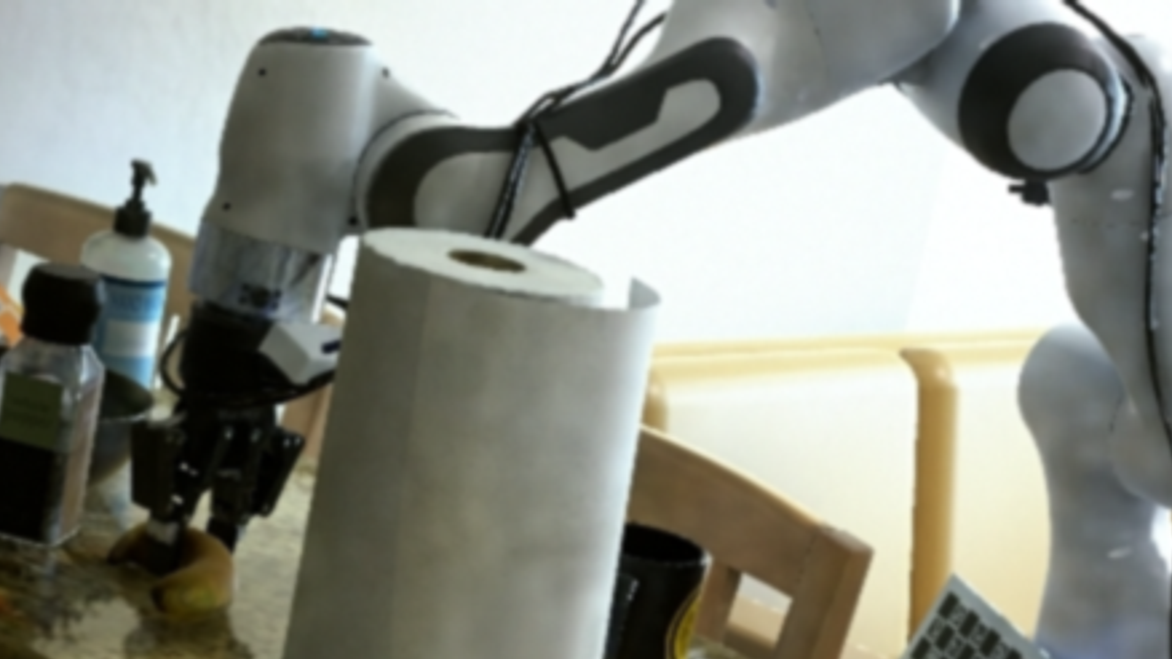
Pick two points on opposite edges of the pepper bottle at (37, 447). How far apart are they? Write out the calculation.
Actual size ~ 13.0 cm
Edge pixels: (22, 540), (55, 343)
Size in pixels = sqrt((55 - 22)**2 + (540 - 343)**2) = 200 px
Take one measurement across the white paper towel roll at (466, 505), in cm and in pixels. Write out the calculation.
Actual size ~ 17.6 cm
Edge pixels: (316, 480), (623, 531)
Size in pixels = sqrt((623 - 316)**2 + (531 - 480)**2) = 311 px
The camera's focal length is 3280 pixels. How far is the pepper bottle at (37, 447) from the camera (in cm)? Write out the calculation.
Distance from the camera = focal length * actual size / size in pixels = 3280 * 13.0 / 200 = 213.2 cm
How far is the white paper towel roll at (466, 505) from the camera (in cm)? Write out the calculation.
Distance from the camera = focal length * actual size / size in pixels = 3280 * 17.6 / 311 = 185.6 cm
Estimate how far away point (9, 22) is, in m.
2.883
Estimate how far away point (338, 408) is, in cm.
183.3
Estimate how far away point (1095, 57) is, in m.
2.078
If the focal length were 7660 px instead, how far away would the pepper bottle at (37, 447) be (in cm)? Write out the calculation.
Distance from the camera = focal length * actual size / size in pixels = 7660 * 13.0 / 200 = 497.9 cm
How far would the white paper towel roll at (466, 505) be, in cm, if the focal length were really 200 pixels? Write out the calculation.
Distance from the camera = focal length * actual size / size in pixels = 200 * 17.6 / 311 = 11.3 cm
